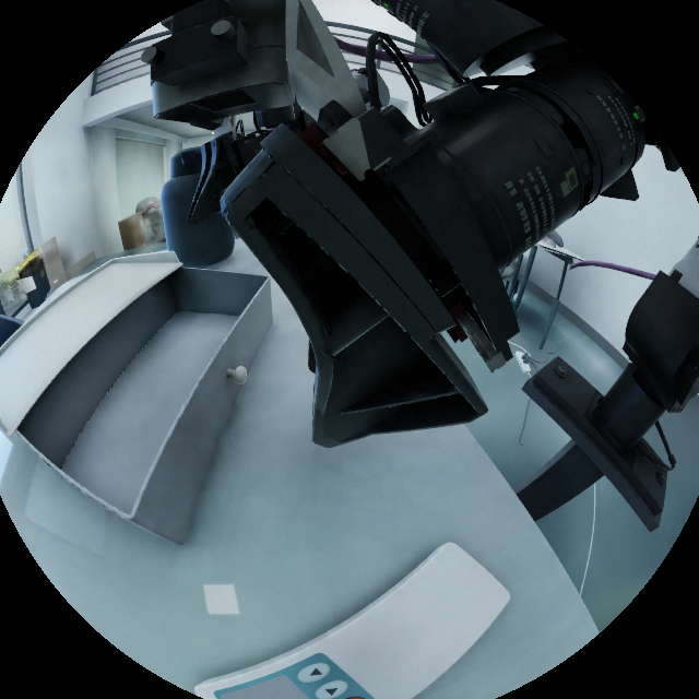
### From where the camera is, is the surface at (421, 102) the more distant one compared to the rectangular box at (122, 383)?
no

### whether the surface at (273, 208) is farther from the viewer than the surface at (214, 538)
no

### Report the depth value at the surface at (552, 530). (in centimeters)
around 65.2 centimeters

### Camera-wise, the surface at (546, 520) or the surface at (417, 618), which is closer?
the surface at (417, 618)

